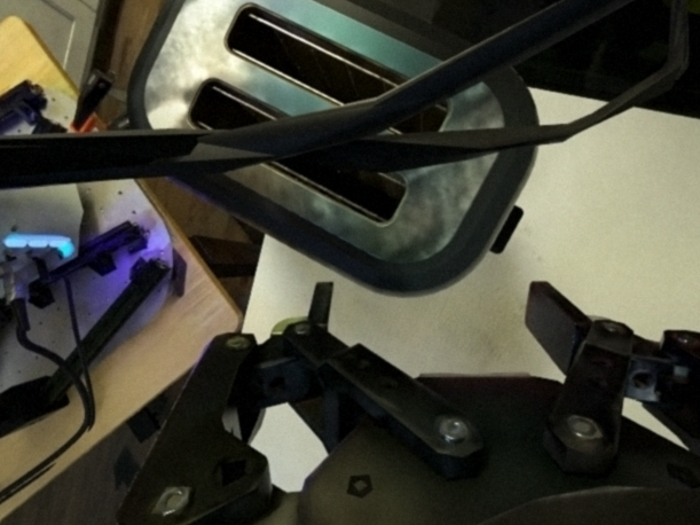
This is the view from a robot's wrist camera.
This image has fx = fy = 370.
Operator: Please tell me the depth of the surface at (458, 200) as seen from the camera. [millimetres]
Robot: 188
Operator: Which is nearer to us in this shot, the surface at (597, 151) or the surface at (441, 209)?
Robot: surface at (441, 209)
Operator: How far back from the lens is the surface at (177, 209)? [millimetres]
Robot: 1445
Operator: Give me the depth of the surface at (457, 369). [millimetres]
Robot: 373
